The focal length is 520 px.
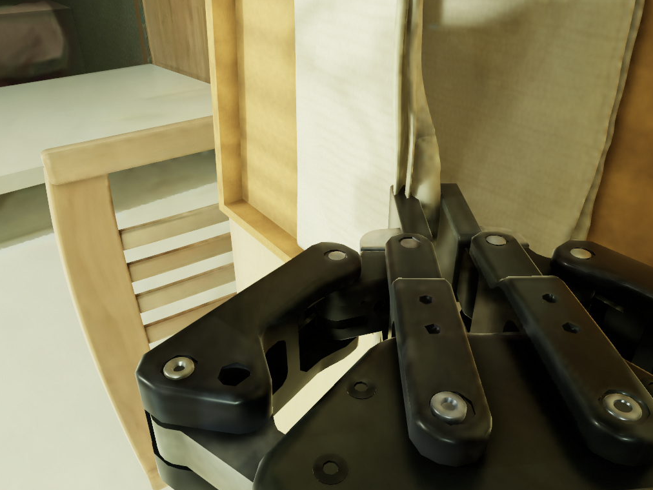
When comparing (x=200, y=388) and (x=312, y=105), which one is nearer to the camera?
(x=200, y=388)

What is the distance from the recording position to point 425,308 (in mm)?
98

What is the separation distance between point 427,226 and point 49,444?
90.1 cm

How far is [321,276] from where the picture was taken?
11.5 centimetres

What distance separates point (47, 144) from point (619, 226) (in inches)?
58.71

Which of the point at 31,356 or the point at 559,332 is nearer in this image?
the point at 559,332

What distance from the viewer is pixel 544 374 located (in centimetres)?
9.0

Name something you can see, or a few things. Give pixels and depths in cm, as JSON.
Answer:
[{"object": "wooden chair", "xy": [80, 210], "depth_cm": 56.4}, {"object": "wooden tray", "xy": [227, 105], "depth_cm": 36.6}]

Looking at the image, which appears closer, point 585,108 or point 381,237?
point 381,237

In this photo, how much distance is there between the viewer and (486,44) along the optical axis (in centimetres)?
20.5

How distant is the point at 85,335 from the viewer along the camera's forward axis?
632mm

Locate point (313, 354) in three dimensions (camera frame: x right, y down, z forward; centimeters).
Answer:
(-0.3, 2.6, 12.6)

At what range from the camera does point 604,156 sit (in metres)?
0.19

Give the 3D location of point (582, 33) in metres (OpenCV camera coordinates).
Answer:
(0.086, -0.071, 0.175)

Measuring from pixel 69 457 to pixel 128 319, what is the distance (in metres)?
0.33

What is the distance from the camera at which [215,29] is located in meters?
0.33

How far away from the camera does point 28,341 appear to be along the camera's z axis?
103.8cm

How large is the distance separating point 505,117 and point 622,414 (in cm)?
15.5
